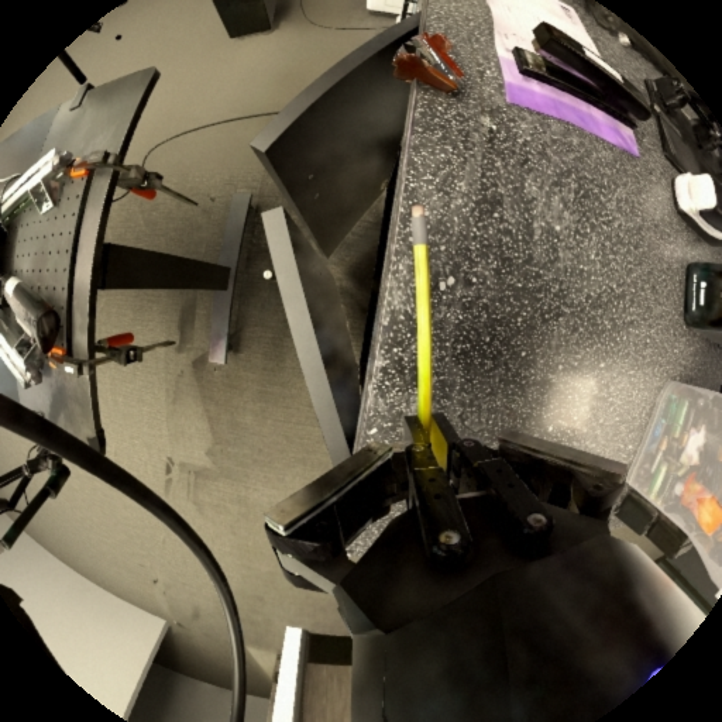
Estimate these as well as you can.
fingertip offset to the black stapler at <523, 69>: Right: 10.9 centimeters, up: 29.7 centimeters and forward: 3.9 centimeters.
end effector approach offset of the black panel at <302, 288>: 8.3 centimeters.
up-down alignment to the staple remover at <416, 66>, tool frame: Up: 25.5 centimeters.
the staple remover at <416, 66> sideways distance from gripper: Right: 0.5 centimeters.
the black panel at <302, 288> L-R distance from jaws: Left: 8.3 centimeters.
